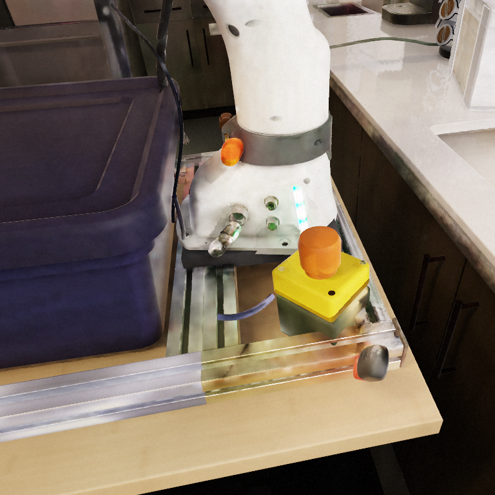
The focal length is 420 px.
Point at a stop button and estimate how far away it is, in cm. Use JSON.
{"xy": [332, 294], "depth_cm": 40.1}
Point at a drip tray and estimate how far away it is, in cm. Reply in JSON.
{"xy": [395, 11], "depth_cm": 141.0}
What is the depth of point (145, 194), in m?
0.350
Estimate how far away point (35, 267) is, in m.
0.351
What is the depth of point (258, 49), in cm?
40.0
